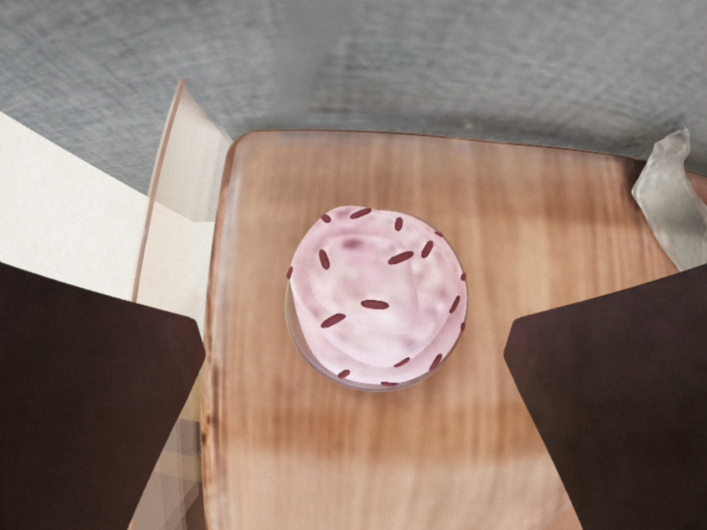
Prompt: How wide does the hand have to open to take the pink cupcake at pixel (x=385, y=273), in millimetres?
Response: 46 millimetres

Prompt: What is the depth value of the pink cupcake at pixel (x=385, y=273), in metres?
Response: 0.073 metres

